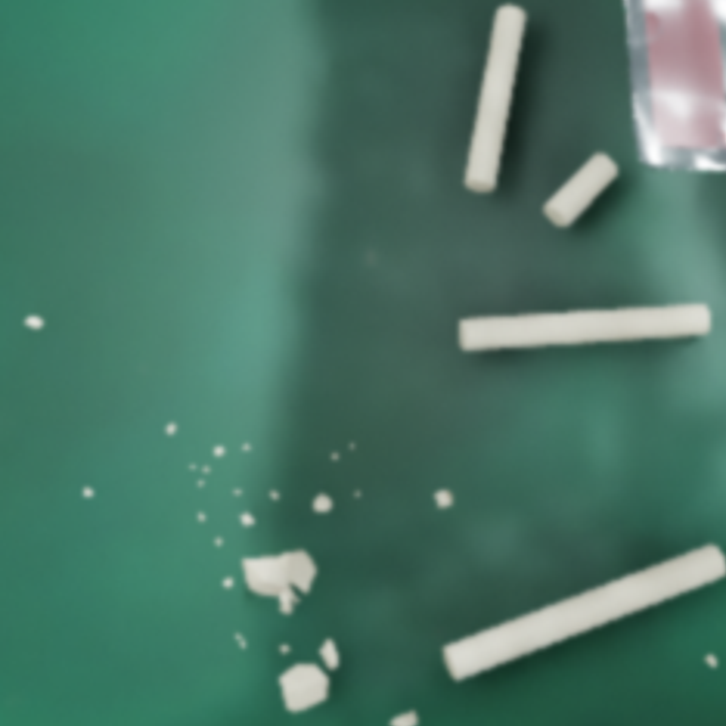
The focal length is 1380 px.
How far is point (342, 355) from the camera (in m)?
0.201
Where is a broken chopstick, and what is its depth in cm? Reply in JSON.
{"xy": [488, 131], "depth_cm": 20.9}
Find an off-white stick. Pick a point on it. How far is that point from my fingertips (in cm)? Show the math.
Where the fingertips would meet: at (318, 725), depth ≈ 10.1 cm
Off-white stick: at (482, 643), depth ≈ 18.5 cm
Ahead = object depth - fingertip depth = 18.5 - 10.1 = 8.4 cm
Right of the fingertips ≈ 2.4 cm
Down from the fingertips ≈ 2.0 cm
Total distance = √(ahead² + right² + down²) = √(8.4² + 2.4² + 2.0²) = 9.0 cm
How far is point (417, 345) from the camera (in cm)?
20.2
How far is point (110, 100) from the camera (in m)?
0.210
